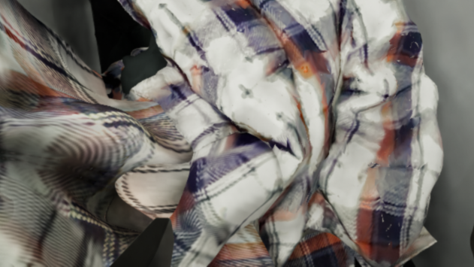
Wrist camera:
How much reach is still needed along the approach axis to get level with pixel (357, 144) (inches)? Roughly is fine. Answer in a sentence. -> Moving straight along its axis, the tool tip reaches the level of pixel (357, 144) after 10 in.
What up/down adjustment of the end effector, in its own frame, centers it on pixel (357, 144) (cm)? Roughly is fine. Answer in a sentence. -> In the end effector's frame, the vertical correction needed to align with pixel (357, 144) is 15 cm down.
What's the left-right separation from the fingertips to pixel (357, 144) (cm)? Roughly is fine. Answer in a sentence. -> The off-center distance of pixel (357, 144) from the gripper centerline is 6 cm right.
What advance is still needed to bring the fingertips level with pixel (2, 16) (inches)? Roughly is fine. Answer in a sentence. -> Counting only the direction the gripper points, pixel (2, 16) is ahead of the jaw tips by 7 in.
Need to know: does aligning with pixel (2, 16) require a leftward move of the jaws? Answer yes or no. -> Yes.
